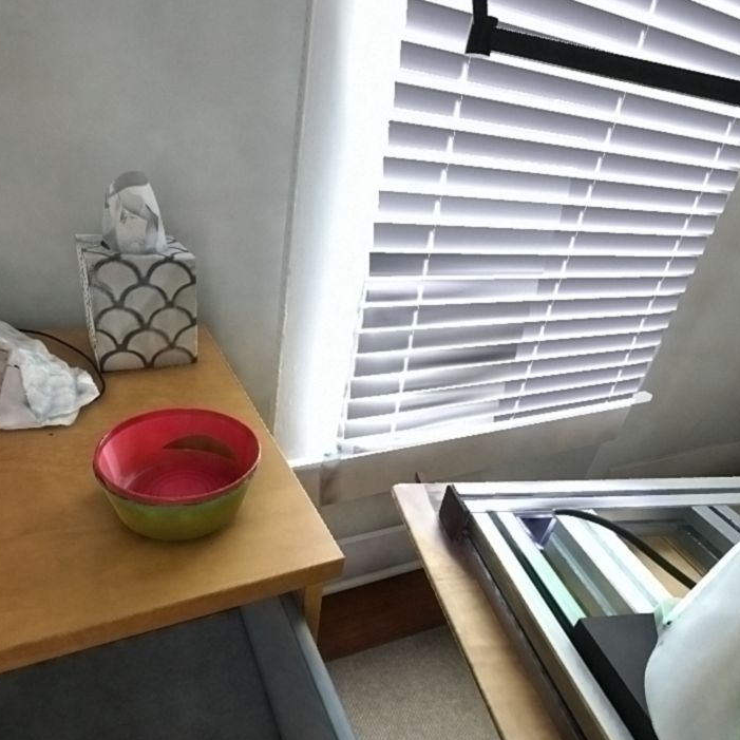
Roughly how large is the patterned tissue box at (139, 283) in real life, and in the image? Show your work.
Physical span ≈ 20.8 cm
Edge pixels: (124, 173), (152, 368)
Span in the image = sqrt((152 - 124)^2 + (368 - 173)^2) = 197 px
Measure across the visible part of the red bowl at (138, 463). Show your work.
Physical span ≈ 12.2 cm
Edge pixels: (93, 456), (259, 456)
Span in the image = 259 - 93 = 166 px
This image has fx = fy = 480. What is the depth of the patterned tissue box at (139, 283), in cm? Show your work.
Depth = focal length * physical span / span in the image = 480 * 20.8 / 197 = 50.7 cm
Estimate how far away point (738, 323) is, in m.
1.391
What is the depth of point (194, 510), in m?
0.328
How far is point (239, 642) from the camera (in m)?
0.532
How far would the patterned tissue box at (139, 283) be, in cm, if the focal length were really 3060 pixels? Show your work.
Depth = focal length * physical span / span in the image = 3060 * 20.8 / 197 = 323.1 cm
